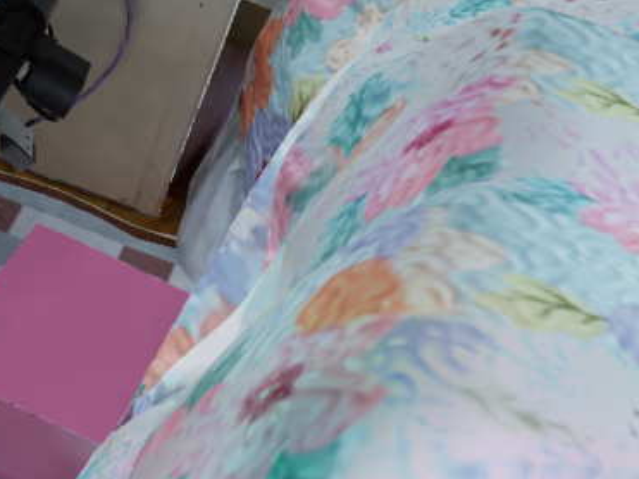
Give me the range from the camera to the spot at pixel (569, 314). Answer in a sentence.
The spot at pixel (569, 314) is at a depth of 91.3 cm.
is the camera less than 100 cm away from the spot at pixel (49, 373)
no
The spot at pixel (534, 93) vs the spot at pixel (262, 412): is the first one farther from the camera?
yes
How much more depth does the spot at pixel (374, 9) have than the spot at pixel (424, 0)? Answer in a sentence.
In this image, the spot at pixel (374, 9) is behind the spot at pixel (424, 0) by roughly 36.8 cm.
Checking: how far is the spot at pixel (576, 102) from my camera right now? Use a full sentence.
The distance between the camera and the spot at pixel (576, 102) comes out to 110.8 cm.
